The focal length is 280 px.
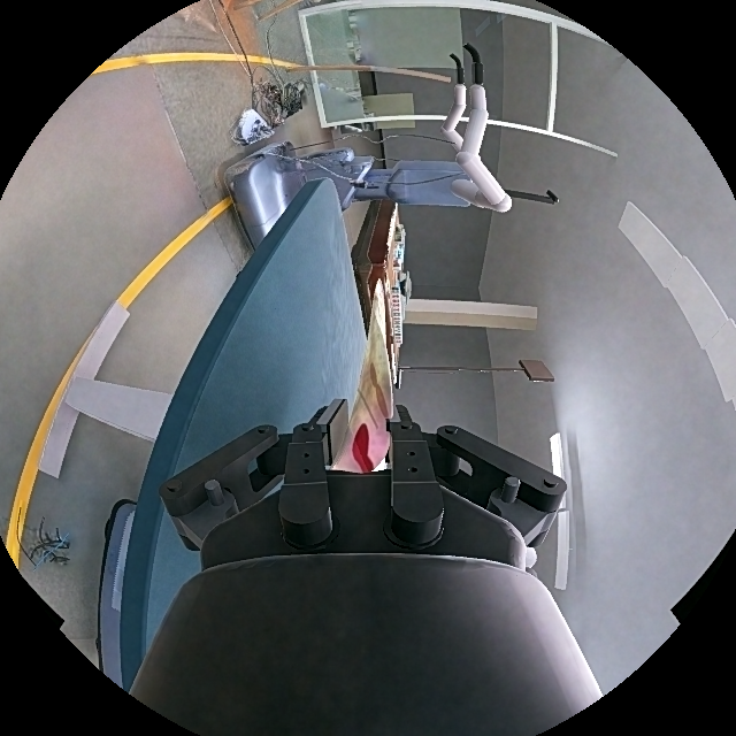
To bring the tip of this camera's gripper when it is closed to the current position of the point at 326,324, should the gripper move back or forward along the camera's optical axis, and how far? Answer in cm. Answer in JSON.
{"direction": "forward", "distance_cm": 24.0}

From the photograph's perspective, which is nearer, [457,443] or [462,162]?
[457,443]

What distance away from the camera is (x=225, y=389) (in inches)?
7.10

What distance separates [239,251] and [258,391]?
1306 mm

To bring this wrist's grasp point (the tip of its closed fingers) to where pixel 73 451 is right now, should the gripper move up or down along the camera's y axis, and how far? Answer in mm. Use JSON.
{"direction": "down", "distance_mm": 206}

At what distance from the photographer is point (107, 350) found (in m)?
0.562

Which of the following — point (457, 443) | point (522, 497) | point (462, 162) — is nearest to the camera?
point (522, 497)

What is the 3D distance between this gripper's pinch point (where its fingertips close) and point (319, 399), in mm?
235

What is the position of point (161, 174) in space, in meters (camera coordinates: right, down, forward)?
(-0.752, -0.706, 0.639)

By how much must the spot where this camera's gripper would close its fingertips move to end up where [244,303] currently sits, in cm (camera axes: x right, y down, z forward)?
(-9.3, -7.8, 4.4)

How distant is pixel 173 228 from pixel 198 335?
17.97 inches

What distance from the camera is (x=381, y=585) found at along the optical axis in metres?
0.022

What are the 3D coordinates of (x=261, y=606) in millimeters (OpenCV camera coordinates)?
(-11, 24, 19)

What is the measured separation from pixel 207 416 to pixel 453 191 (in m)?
1.389

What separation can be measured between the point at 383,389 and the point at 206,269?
1.209 meters

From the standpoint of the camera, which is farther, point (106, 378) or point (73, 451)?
point (106, 378)

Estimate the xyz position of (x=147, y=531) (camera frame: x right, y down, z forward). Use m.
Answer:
(-0.125, 0.093, 0.104)

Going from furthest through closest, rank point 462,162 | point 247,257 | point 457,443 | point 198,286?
point 247,257 → point 198,286 → point 462,162 → point 457,443

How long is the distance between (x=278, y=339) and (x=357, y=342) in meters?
0.354

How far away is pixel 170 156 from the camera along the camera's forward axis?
2.123 ft

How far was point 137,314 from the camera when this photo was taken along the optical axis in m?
0.691

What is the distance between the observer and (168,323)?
84.1 centimetres

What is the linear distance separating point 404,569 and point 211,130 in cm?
151.5

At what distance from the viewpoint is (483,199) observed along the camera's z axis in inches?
37.99

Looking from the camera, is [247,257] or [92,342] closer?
[92,342]

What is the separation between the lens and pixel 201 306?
101.8 cm

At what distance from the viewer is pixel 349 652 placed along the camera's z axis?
15 millimetres
